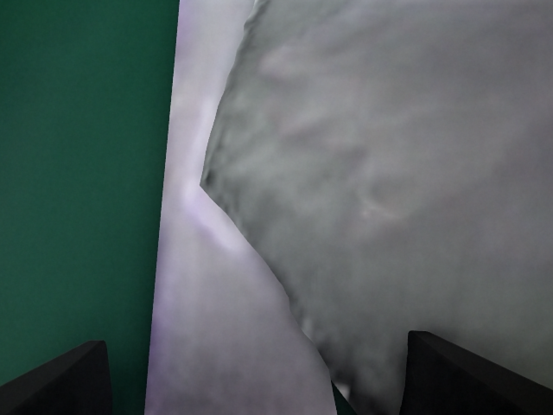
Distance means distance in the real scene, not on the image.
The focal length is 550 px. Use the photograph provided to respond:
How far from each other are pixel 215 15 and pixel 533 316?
0.09 meters

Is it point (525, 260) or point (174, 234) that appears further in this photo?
point (174, 234)

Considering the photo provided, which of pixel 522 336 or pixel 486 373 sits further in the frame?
pixel 522 336

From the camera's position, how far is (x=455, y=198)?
0.278ft

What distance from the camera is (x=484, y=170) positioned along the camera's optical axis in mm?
84

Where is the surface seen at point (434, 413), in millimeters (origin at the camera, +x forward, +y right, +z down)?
(75, 21, 27)

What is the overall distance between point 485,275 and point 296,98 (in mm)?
44

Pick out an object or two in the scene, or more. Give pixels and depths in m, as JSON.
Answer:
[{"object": "glue tube", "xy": [249, 361], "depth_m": 0.095}]

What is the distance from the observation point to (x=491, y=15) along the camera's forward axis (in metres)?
0.10

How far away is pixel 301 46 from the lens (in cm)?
11.1

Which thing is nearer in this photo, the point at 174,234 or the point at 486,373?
the point at 486,373

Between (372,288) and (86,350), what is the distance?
0.04m

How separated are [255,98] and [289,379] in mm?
51

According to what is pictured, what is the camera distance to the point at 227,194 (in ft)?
0.33

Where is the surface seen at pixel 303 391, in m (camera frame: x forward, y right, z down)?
(0.096, 0.005, 0.032)

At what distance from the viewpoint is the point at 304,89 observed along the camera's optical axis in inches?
3.99

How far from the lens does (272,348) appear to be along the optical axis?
0.10m

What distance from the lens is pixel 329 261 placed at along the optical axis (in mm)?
90
